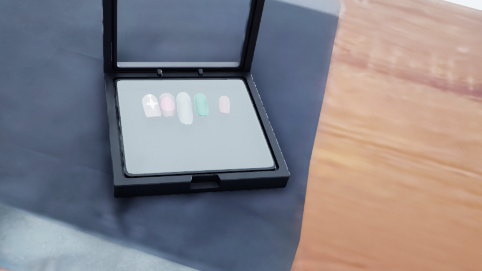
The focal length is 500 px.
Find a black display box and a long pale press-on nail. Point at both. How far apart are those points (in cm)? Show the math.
Black display box: at (158, 43), depth: about 30.0 cm
Long pale press-on nail: at (187, 109), depth: about 28.8 cm
Offset across the image: about 4.4 cm
Depth offset = 30.0 - 28.8 = 1.2 cm
Total distance = sqrt(offset across the image^2 + depth offset^2) = sqrt(4.4^2 + 1.2^2) = 4.6 cm
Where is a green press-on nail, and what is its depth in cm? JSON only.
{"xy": [200, 99], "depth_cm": 29.5}
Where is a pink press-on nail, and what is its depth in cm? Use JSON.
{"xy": [166, 99], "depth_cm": 29.0}
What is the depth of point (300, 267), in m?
0.241
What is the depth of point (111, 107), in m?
0.283
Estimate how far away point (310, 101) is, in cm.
32.9
